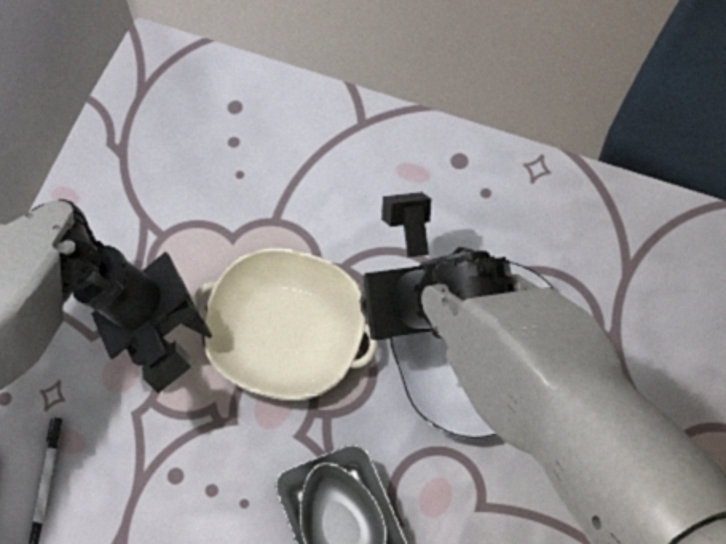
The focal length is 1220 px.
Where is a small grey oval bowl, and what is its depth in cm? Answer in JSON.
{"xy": [339, 511], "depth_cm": 125.5}
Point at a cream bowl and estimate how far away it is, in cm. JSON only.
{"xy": [302, 300], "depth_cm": 135.7}
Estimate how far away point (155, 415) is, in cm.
133.8
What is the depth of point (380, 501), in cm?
123.8
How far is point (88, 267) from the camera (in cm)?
110.5
